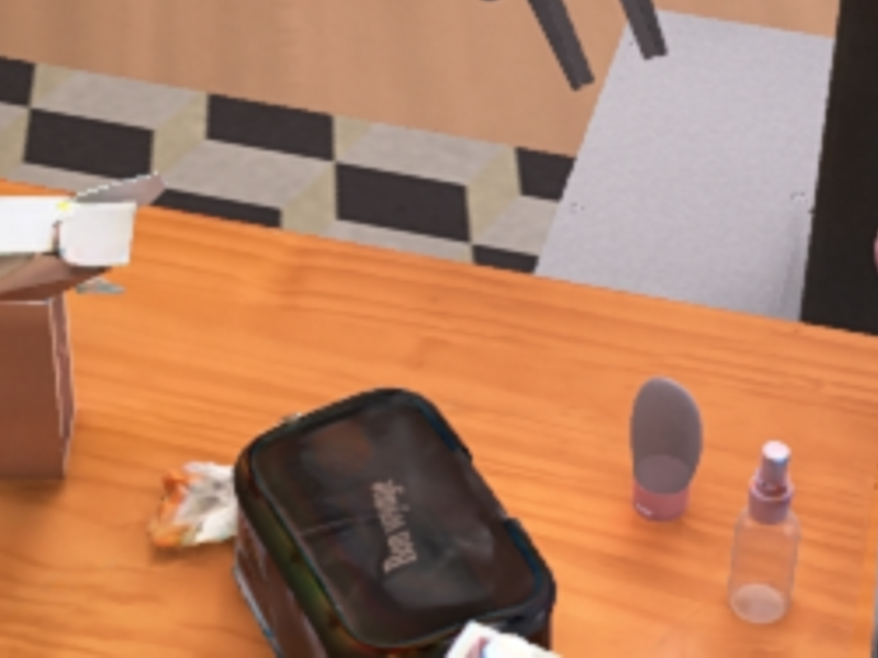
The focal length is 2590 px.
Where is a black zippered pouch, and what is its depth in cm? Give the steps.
Position in the image: (344, 579)
Endpoints: (237, 523), (521, 523)
Size in the image = 521 − 237 = 284 px
Real size ≈ 14.5 cm
Distance = focal length × real size ÷ size in the image = 2590 × 14.5 ÷ 284 = 132.2 cm
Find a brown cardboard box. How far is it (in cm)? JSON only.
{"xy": [36, 271], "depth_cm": 130.7}
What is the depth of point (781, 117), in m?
2.228
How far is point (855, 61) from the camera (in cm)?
183.0
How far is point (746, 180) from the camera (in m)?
2.155
